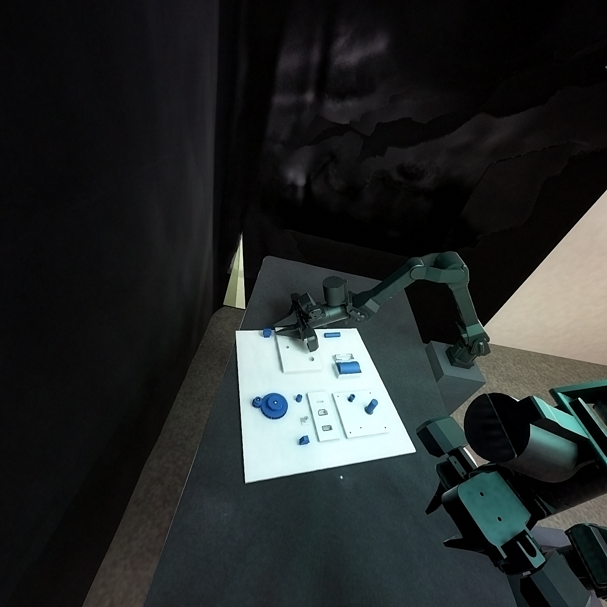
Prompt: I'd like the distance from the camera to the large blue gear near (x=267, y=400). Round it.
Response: About 25 inches from the camera.

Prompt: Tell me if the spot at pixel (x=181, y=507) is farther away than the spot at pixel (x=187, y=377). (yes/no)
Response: no

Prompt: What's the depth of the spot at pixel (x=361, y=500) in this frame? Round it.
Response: Its depth is about 21 inches.

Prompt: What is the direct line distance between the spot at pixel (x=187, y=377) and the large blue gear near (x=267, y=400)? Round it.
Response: Estimated: 45 inches.

